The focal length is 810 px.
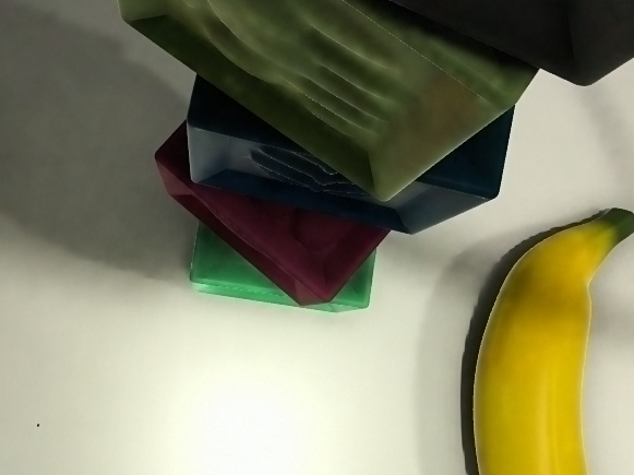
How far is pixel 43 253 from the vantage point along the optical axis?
0.924ft

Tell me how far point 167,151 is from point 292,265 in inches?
1.55

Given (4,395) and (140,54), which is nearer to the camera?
(4,395)

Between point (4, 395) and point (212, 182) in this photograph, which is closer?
point (212, 182)

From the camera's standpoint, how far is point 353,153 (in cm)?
12.9

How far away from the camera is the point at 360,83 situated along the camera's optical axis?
105 millimetres

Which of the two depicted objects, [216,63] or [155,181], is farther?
[155,181]

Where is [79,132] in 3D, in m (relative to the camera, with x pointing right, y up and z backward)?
(-0.086, 0.038, -0.289)

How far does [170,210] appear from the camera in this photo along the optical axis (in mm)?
290

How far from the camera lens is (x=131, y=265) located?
28.6 centimetres

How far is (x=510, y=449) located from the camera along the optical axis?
0.874 feet

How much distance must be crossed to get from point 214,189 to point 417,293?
0.434 feet

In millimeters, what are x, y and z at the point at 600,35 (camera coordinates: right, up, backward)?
(25, 18, -73)

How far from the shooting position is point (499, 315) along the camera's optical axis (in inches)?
10.97

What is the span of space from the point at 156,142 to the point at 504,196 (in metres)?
0.132

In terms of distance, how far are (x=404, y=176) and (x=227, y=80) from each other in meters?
0.034

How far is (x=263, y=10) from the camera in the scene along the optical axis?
0.329 feet

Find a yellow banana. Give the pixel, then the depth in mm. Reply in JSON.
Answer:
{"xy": [547, 415], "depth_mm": 265}
